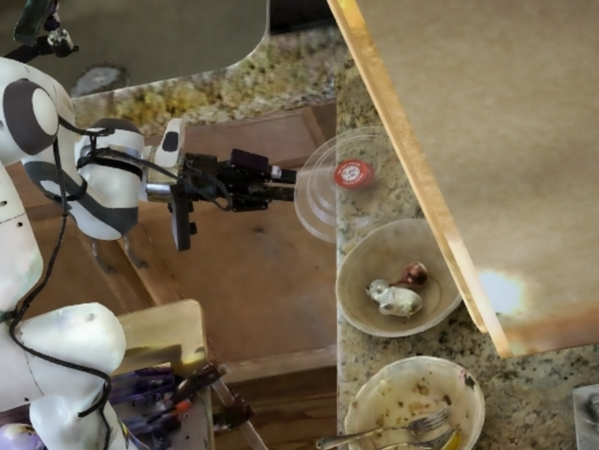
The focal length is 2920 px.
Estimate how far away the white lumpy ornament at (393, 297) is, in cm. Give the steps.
Physical size ≈ 4.2 cm
Opposite edges: (387, 314), (397, 287)
Size in the image = √((397 - 387)² + (314 - 287)²) = 29 px
Depth = focal length · physical size / size in the image = 2920 · 4.2 / 29 = 422.9 cm
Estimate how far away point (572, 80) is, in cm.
318.1
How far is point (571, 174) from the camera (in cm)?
332.0
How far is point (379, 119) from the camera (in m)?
4.531
